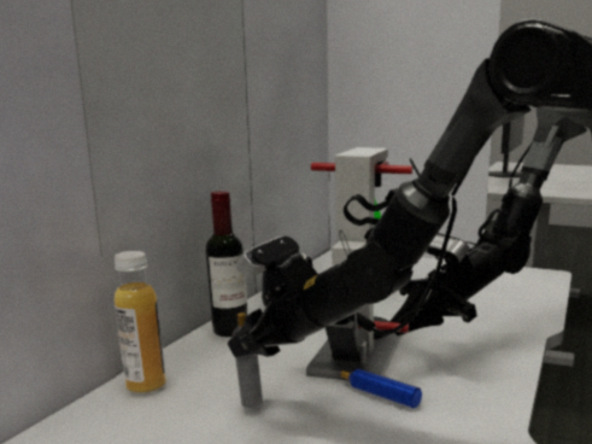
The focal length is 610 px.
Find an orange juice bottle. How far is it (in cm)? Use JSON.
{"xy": [141, 339], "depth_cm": 80.7}
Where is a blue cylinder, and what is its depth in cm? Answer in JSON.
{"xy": [403, 395], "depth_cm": 79.6}
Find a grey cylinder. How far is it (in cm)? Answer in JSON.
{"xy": [250, 384], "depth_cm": 77.2}
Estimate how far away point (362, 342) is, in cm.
89.5
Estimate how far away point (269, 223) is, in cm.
127.0
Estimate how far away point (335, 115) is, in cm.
150.3
